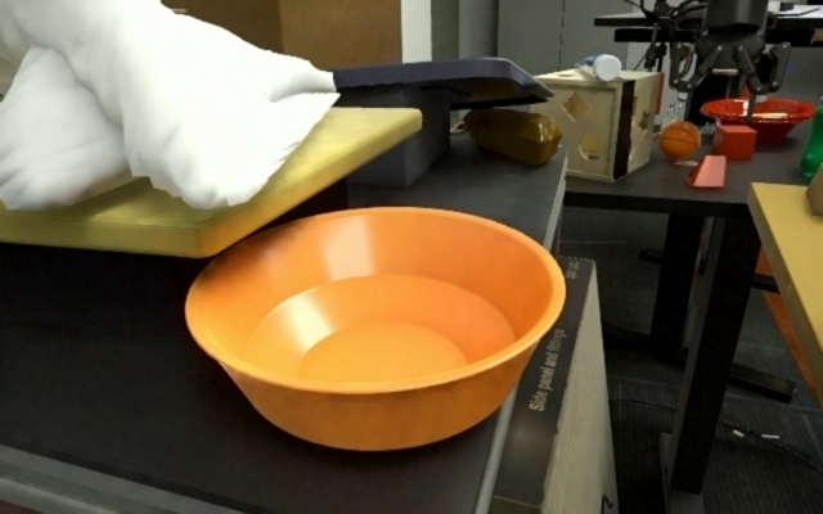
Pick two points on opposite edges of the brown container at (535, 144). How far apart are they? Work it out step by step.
Real size ~ 5.1 cm
Opposite edges: (503, 154), (518, 112)
Size in the image = sqrt((518 - 503)**2 + (154 - 112)**2) = 45 px
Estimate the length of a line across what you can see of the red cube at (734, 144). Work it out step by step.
Real size ~ 5.5 cm
Opposite edges: (734, 125), (734, 160)
Size in the image = 160 - 125 = 35 px
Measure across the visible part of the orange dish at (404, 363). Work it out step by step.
Real size ~ 14.2 cm
Opposite edges: (189, 328), (549, 328)
Size in the image = 549 - 189 = 360 px
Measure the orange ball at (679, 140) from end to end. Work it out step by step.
Real size ~ 6.2 cm
Opposite edges: (679, 120), (679, 160)
Size in the image = 160 - 120 = 40 px
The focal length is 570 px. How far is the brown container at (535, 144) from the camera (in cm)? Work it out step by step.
Distance = focal length * real size / size in the image = 570 * 5.1 / 45 = 64.6 cm
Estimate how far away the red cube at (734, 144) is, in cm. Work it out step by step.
Distance = focal length * real size / size in the image = 570 * 5.5 / 35 = 89.6 cm
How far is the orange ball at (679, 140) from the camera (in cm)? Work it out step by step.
Distance = focal length * real size / size in the image = 570 * 6.2 / 40 = 88.3 cm
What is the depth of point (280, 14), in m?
0.81
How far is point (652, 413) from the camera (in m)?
1.45
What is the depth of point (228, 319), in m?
0.27
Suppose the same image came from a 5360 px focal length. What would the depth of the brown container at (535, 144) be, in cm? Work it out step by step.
Distance = focal length * real size / size in the image = 5360 * 5.1 / 45 = 607.5 cm
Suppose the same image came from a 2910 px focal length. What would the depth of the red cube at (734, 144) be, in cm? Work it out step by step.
Distance = focal length * real size / size in the image = 2910 * 5.5 / 35 = 457.3 cm
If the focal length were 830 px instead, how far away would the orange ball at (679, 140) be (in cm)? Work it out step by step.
Distance = focal length * real size / size in the image = 830 * 6.2 / 40 = 128.7 cm
